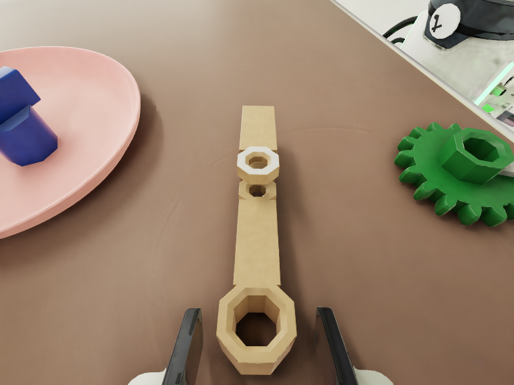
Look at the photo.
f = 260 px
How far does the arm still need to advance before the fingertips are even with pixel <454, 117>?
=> 0.144 m
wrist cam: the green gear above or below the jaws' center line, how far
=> 0.050 m up
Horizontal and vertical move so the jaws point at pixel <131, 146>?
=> 0.100 m left, 0.062 m up
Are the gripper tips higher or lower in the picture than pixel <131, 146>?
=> lower
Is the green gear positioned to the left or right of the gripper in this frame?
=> right
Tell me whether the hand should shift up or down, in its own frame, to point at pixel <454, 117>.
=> up
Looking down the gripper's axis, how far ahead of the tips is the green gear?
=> 0.065 m
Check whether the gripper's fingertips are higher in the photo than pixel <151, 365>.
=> yes
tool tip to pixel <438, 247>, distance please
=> 0.122 m
